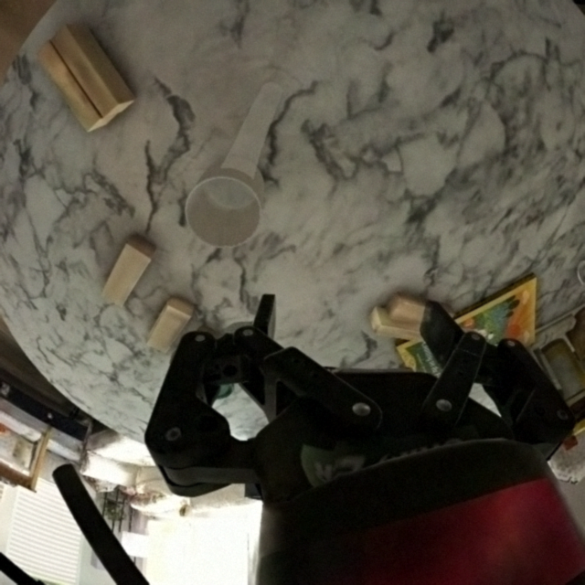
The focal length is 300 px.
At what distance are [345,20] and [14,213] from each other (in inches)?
12.51

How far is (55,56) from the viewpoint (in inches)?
3.78

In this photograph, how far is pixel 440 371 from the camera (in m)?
0.357

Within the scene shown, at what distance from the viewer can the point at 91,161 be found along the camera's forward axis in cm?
17.2

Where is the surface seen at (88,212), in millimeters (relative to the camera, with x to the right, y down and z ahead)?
(-171, -67, 200)

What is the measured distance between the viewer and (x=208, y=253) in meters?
0.237

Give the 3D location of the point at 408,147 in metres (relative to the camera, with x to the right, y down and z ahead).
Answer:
(0.082, -0.103, 0.181)

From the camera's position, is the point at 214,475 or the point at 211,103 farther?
the point at 211,103

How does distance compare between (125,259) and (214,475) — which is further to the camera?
(125,259)

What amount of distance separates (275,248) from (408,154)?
126 mm

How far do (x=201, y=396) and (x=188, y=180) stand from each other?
0.160 m

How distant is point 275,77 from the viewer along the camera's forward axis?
149 mm

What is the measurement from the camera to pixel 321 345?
0.324m

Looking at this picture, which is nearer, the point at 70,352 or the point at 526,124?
the point at 526,124

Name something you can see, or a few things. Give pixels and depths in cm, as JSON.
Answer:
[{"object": "measuring cup", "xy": [224, 207], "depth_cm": 20.8}, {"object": "wooden block", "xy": [377, 313], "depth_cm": 27.8}]

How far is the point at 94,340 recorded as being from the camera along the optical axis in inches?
12.21

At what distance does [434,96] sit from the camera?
6.07 inches

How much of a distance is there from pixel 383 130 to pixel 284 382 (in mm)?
174
